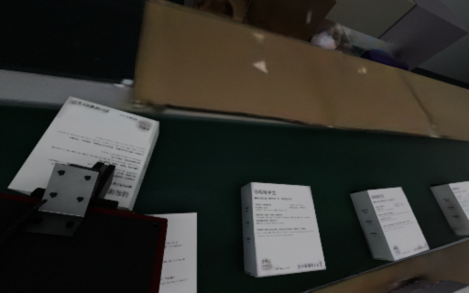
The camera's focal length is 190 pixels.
Q1. What's the actual width of the small white box at pixel <267, 235> in inches? A rough figure will do. Format: JSON
A1. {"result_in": 5}

Q2. Next, the distance between the brown cardboard sheet at pixel <248, 65> and the small white box at pixel <267, 235>. Measure in inches. A rough figure will do. Format: JSON
A2. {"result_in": 15}

Q3. At what distance from the camera does the small white box at pixel <267, 235> appear in inches? A rough figure will do. Format: JSON
A3. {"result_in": 11}

